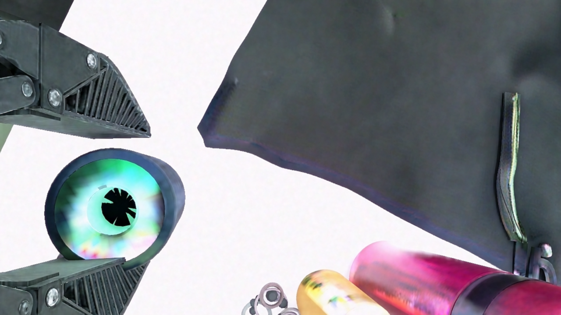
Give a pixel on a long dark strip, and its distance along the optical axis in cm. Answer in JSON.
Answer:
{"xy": [512, 227], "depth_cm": 44.0}

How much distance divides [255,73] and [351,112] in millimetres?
96

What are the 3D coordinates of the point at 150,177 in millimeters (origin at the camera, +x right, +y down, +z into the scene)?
(-48, 7, 169)

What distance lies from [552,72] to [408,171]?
18.9cm

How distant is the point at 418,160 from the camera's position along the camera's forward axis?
434 millimetres

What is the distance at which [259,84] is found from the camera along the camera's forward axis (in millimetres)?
410

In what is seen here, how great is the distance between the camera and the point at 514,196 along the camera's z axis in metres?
0.45

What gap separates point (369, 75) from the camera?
1.412ft

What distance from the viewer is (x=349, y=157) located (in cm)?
42.0

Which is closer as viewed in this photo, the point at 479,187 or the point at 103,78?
the point at 103,78

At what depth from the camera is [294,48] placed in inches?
16.50

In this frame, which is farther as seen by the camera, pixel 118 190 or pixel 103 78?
pixel 118 190

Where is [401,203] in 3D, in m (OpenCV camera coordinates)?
(0.114, 0.043, 0.427)

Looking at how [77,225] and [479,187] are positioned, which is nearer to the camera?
[77,225]

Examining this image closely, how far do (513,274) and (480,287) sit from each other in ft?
0.07

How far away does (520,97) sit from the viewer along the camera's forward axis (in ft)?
1.50

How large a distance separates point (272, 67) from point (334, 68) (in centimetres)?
5.8

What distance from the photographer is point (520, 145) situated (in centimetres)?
45.5
